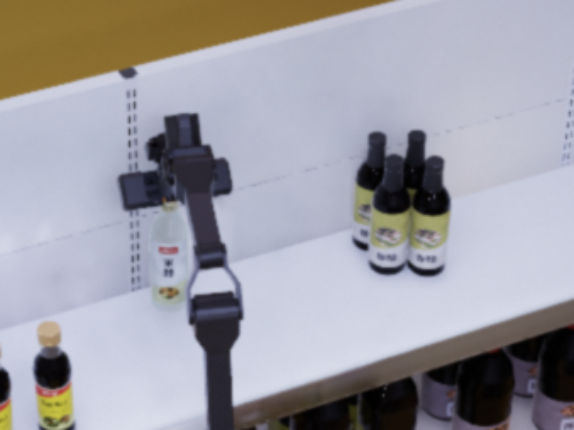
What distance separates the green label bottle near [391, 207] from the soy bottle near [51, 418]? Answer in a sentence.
Measured in 3D, the distance from the green label bottle near [391, 207] to the soy bottle near [51, 418] is 2.4 feet.

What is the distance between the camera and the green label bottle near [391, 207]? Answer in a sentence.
The depth of the green label bottle near [391, 207] is 12.6 feet.

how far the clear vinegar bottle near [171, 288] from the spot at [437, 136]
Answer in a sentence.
The Euclidean distance from the clear vinegar bottle near [171, 288] to the spot at [437, 136] measures 2.0 feet.

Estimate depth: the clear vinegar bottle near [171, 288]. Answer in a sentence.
In camera coordinates, the clear vinegar bottle near [171, 288] has a depth of 12.3 feet.

